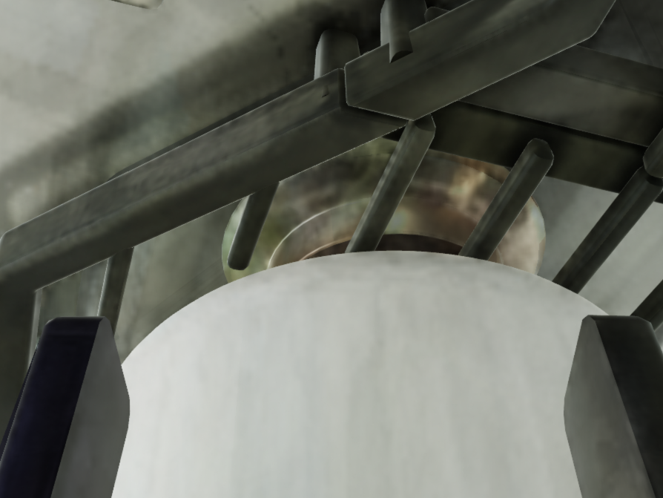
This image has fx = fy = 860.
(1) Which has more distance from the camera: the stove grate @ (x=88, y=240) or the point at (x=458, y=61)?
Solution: the stove grate @ (x=88, y=240)
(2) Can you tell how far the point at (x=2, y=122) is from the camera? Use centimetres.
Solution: 27.4 centimetres
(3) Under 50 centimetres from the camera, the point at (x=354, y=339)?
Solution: yes
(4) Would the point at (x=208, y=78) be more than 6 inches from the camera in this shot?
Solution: yes
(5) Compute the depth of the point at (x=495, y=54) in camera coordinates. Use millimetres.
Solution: 210 millimetres
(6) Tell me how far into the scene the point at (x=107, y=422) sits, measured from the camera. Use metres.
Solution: 0.106 metres
